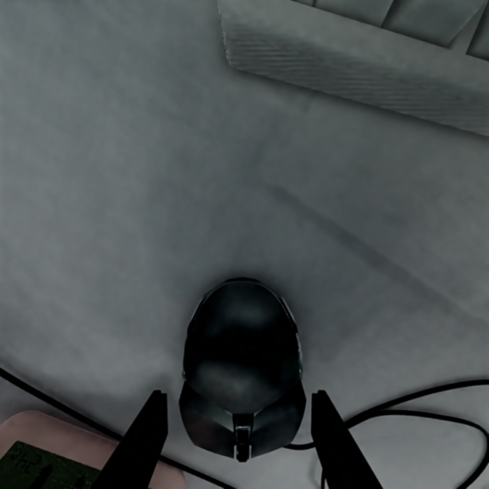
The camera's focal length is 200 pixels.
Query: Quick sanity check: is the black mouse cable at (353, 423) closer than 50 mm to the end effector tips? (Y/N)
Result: N
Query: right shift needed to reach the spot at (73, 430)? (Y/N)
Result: N
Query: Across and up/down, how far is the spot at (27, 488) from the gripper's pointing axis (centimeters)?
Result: Go 11.9 cm left and 5.3 cm down.
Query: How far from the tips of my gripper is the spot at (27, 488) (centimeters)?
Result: About 13.1 cm from the spot at (27, 488).
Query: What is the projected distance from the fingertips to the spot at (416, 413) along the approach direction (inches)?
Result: About 1.3 in, forward only.
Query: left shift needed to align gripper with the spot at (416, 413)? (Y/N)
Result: N
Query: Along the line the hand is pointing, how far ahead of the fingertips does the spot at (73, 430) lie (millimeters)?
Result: 35 mm more.
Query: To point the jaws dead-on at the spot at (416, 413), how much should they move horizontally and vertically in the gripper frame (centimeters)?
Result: Go 12.1 cm right and 3.3 cm down.
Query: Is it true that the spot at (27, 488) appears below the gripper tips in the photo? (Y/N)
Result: Y.
